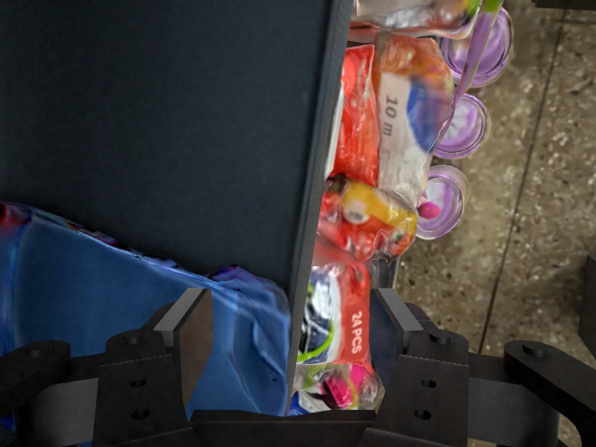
(1) The point at (223,52): nearer than 500 millimeters to the end effector's fingertips? True or false?
Solution: true
(2) Figure out the distance from the fingertips to the point at (265,189).
Solution: 199 millimeters
(3) Give the fingertip-relative position of the point at (261,93), gripper frame.
Solution: left by 24 millimeters, then up by 95 millimeters, then forward by 197 millimeters
